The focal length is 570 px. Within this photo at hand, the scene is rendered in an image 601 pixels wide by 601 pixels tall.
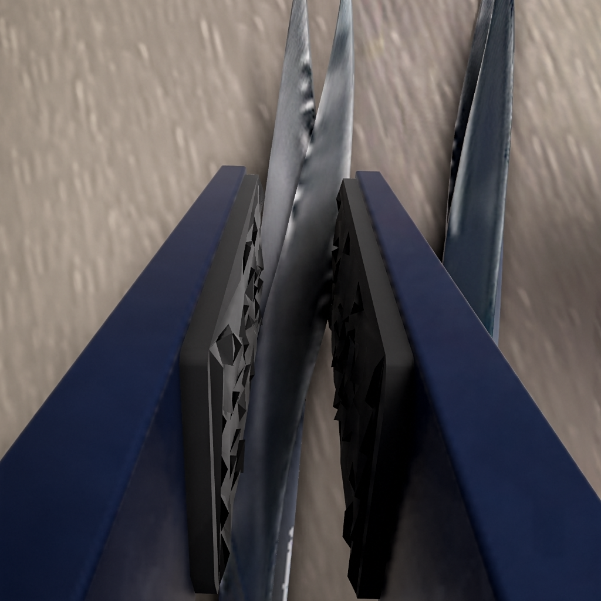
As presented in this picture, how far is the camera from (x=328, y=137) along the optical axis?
95 mm

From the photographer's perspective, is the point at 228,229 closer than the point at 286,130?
Yes

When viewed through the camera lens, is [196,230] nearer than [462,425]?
No

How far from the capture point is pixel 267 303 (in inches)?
3.67

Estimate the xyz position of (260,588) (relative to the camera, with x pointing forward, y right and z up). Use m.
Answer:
(0.090, -0.006, -0.046)

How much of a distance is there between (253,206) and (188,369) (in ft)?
0.122

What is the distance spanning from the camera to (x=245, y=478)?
91 mm

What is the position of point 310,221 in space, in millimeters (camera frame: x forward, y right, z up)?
(94, 2, 13)

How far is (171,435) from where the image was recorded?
3.8 centimetres

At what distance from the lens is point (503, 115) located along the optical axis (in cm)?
10.4

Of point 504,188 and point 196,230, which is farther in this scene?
point 504,188

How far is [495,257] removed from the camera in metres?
0.102

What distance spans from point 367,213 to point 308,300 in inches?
1.07

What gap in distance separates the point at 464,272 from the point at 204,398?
72 millimetres

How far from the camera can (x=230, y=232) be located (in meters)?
0.061

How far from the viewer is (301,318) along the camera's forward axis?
93 millimetres
